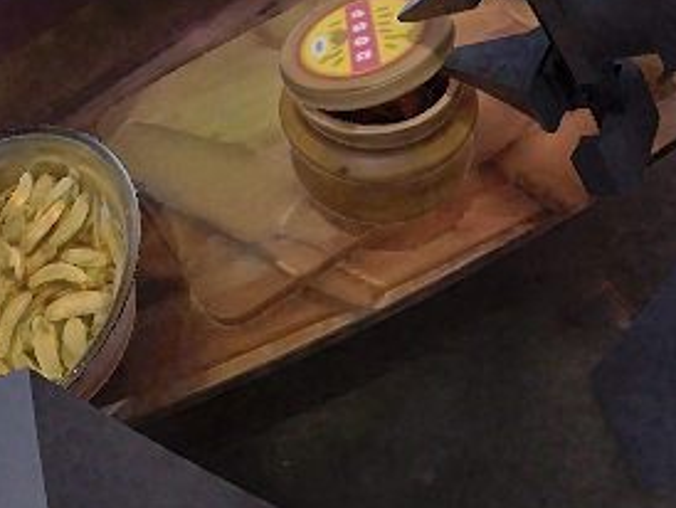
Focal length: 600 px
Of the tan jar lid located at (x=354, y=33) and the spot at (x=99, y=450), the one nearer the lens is the spot at (x=99, y=450).
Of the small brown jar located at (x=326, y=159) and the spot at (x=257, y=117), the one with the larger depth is the spot at (x=257, y=117).
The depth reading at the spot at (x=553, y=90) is 10.3 inches.
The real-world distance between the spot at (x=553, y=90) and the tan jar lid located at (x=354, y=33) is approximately 4.9 inches.
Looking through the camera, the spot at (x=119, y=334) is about 14.8 inches away.
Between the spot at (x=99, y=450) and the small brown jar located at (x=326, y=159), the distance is 8.3 inches.
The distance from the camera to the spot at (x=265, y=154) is 18.2 inches.
